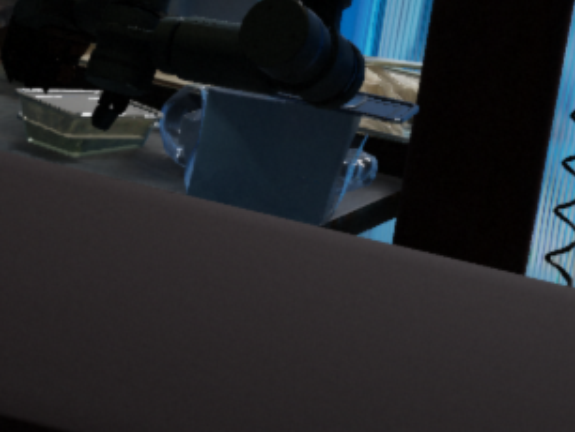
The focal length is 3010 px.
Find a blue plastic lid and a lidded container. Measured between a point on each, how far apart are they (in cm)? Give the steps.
Blue plastic lid: pixel (374, 106), depth ≈ 331.4 cm
Lidded container: pixel (70, 123), depth ≈ 327.9 cm
Offset in the image plane ≈ 33.1 cm
Depth offset = 331.4 − 327.9 = 3.5 cm
Straight-line distance = √(offset in the image plane² + depth offset²) = √(33.1² + 3.5²) = 33.3 cm
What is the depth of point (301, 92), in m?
2.906
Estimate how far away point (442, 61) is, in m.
3.342
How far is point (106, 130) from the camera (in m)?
3.290
